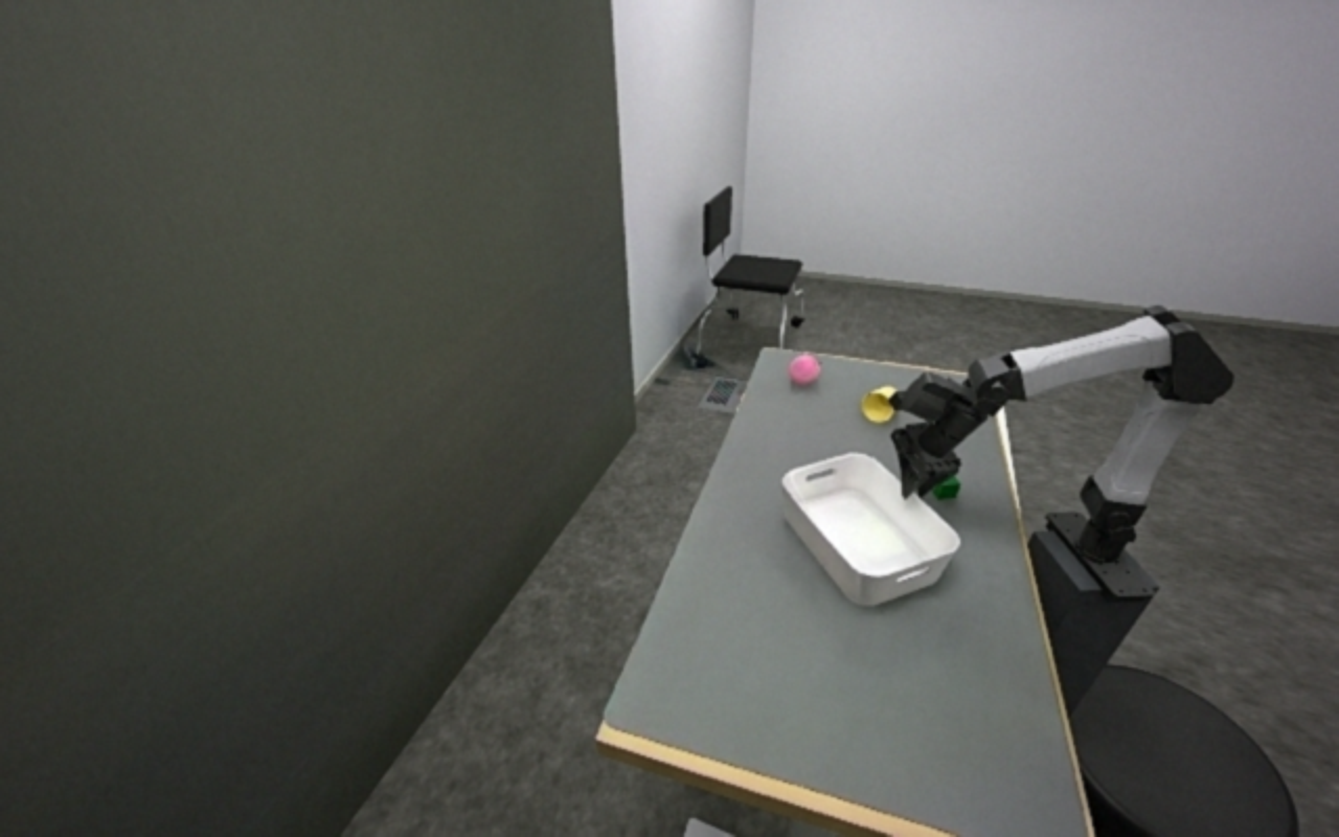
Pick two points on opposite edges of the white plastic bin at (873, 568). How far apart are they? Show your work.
True span: about 29.8 cm
Opposite edges: (803, 466), (924, 587)
Span in pixels = sqrt((924 - 803)^2 + (587 - 466)^2) = 171 px
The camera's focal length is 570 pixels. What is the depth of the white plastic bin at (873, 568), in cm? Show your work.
Depth = focal length * true span / span in pixels = 570 * 29.8 / 171 = 99.3 cm
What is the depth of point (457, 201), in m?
1.330
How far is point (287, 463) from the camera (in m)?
1.047
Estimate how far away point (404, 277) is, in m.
1.225
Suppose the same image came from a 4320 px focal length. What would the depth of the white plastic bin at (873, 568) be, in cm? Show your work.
Depth = focal length * true span / span in pixels = 4320 * 29.8 / 171 = 752.8 cm
